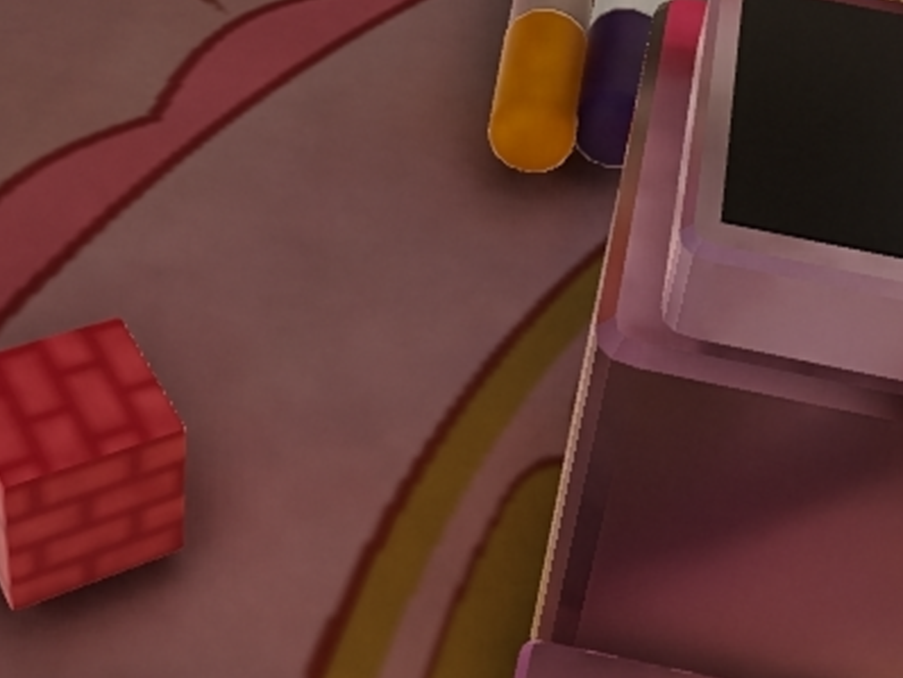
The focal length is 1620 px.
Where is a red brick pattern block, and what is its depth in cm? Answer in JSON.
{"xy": [76, 506], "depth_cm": 17.1}
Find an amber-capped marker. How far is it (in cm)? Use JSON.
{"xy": [534, 132], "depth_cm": 24.7}
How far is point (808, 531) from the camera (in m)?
0.139
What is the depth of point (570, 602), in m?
0.149
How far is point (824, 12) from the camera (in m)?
0.158
